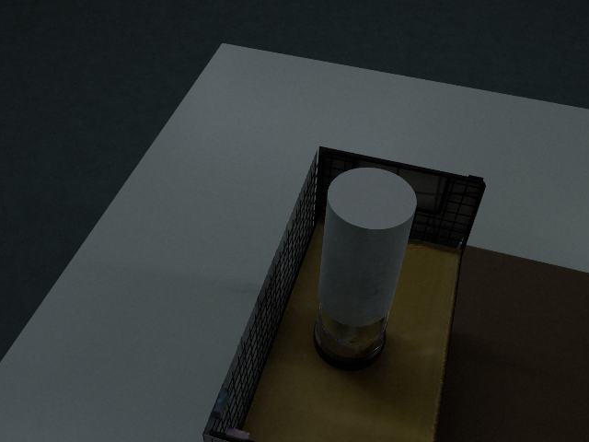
> The white jar at x=332, y=342 — depth?
20.5 in.
> At what distance from the camera does pixel x=356, y=177 appear?
17.5 in.
> Tell me how far into the scene pixel x=17, y=340 sits, measured from the camera.
28.9 in.
> Which one's further back, pixel x=352, y=164 or pixel x=253, y=419?
Pixel x=352, y=164.
> Pixel x=387, y=243 further away than pixel x=502, y=278? Reply YES or NO.
NO.
> What's the depth to pixel x=532, y=397?
27.6 in.
> Can you estimate how far pixel x=17, y=340 is from the white jar at x=332, y=342?
16.6 in.
> Tell me the distance between pixel x=387, y=243 and pixel x=502, y=278.
17.7 in.
